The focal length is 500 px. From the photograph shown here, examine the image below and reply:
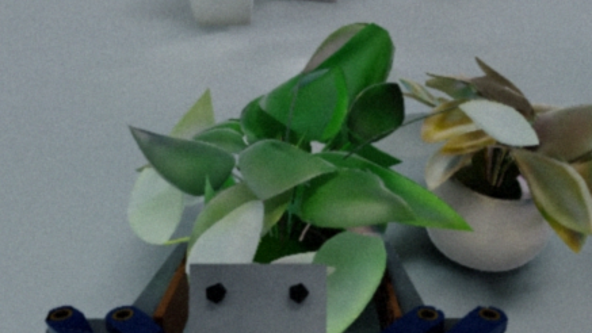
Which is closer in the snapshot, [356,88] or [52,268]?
[356,88]

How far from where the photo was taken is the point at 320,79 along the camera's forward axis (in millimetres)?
196

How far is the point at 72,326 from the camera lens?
0.144 metres

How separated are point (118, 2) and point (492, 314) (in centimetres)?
55.2

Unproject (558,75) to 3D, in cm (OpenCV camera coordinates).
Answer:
(21.5, -7.4, 41.0)

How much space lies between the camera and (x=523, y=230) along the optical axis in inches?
8.19

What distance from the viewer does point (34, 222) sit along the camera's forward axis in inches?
10.37

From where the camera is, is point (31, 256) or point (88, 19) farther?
point (88, 19)

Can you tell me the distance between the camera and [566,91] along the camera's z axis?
38.5cm

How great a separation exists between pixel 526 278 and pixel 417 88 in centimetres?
10.1

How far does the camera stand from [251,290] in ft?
0.317

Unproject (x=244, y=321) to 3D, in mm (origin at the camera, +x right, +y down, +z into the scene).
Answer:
(-10, 30, 96)

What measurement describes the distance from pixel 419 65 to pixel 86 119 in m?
0.265

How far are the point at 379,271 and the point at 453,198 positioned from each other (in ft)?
0.248

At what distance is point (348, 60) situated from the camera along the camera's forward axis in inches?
7.72

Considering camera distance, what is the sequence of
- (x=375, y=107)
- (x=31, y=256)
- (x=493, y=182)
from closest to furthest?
(x=375, y=107) → (x=493, y=182) → (x=31, y=256)

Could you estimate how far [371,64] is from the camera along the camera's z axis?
0.633 ft
